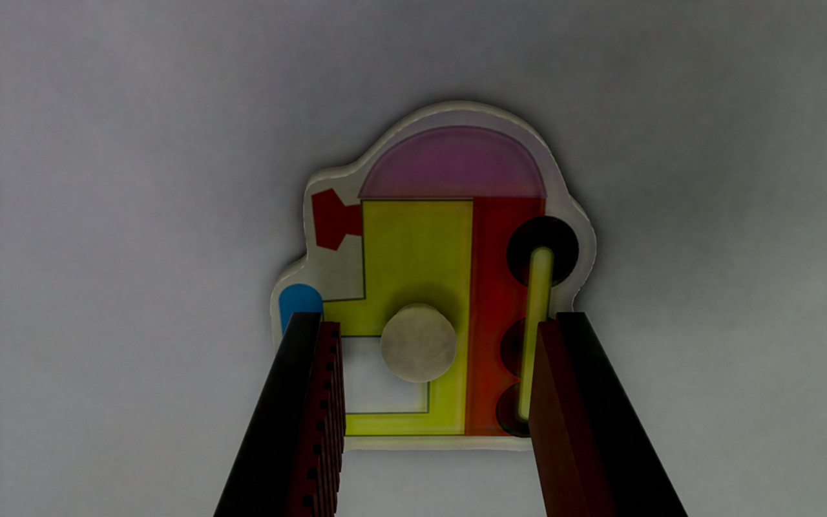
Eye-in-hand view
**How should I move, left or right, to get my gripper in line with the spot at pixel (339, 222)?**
My answer: left.

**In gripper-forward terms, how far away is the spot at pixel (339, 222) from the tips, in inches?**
Around 0.6 inches to go.

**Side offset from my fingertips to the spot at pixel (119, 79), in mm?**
50 millimetres to the left, roughly.

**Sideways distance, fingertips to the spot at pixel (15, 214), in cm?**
Probably 7.2 centimetres to the left.

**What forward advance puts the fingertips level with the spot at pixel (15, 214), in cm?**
1.9 centimetres in the pointing direction.

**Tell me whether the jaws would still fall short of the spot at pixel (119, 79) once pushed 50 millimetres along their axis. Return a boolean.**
False

